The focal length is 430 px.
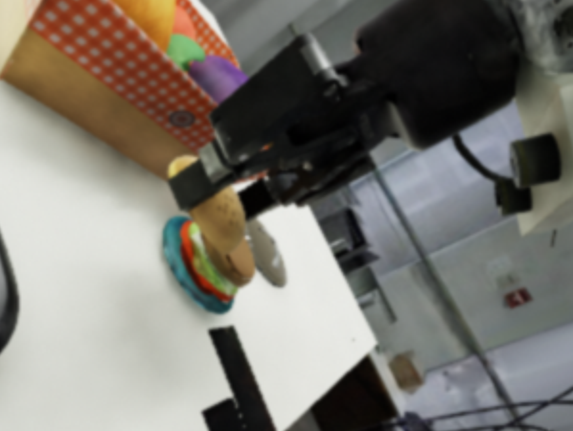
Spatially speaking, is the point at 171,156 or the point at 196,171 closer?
the point at 196,171

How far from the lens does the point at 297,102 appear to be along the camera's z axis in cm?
19.4

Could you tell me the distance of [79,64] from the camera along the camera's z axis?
0.908ft

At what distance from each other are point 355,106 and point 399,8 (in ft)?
0.155

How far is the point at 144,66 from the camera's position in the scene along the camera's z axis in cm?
28.9

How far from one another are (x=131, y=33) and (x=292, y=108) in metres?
0.138

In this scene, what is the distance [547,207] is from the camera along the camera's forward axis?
218 mm

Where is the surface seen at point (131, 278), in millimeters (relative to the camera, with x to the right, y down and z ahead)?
(-113, 45, 292)

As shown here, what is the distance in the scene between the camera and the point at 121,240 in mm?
306

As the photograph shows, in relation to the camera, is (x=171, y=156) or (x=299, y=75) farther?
(x=171, y=156)

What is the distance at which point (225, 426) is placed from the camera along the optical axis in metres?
0.301

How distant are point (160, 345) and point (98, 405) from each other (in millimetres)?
75

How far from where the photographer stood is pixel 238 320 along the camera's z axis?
410 millimetres

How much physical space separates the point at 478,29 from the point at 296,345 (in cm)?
38.8

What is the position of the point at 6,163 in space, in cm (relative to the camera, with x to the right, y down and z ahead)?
(-17.0, -3.2, 24.1)

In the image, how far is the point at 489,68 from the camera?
217 mm
